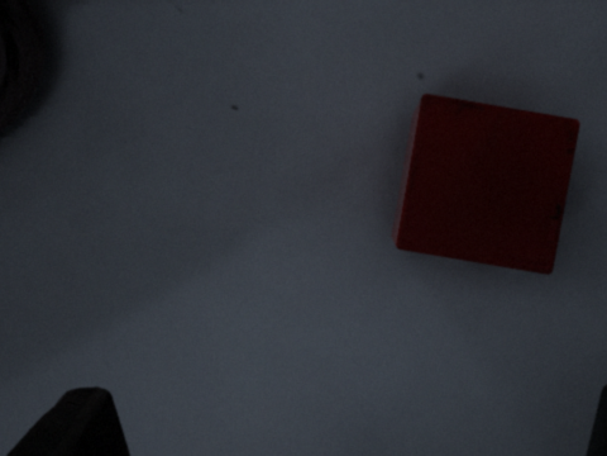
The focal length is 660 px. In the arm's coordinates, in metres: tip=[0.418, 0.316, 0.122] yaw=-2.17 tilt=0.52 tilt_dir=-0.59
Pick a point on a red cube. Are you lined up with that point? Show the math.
Red cube: at (487, 204)
Where the gripper would land: (365, 283)
Offset right in the image ~ 0.038 m
Offset up in the image ~ 0.031 m
Image right, in the arm's axes = (cos(yaw), sin(yaw)) = (cos(-2.17), sin(-2.17)) = (-0.564, -0.826)
Image up, in the arm's axes = (-sin(yaw), cos(yaw)) = (0.826, -0.564)
Move = offset right * image right + offset up * image up = 0.038 * (-0.564, -0.826) + 0.031 * (0.826, -0.564) = (0.004, -0.049) m
Target = tip + move = (0.418, 0.316) + (0.004, -0.049) = (0.422, 0.267) m
Distance to move = sqrt(0.004**2 + (-0.049)**2) = 0.049 m
Lined up (within 0.02 m)? 0.049 >= 0.02, so no
